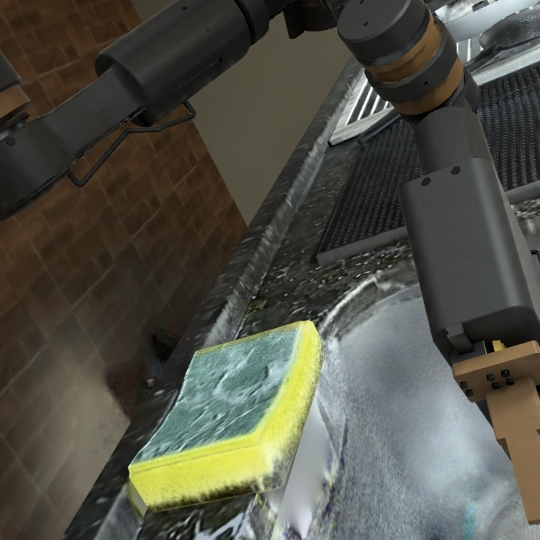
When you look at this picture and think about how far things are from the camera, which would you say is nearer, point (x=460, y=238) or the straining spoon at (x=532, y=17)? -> point (x=460, y=238)
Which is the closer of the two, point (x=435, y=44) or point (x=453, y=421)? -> point (x=435, y=44)
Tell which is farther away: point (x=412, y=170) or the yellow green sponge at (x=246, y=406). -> point (x=412, y=170)
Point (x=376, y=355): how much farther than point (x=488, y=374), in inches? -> 9.1
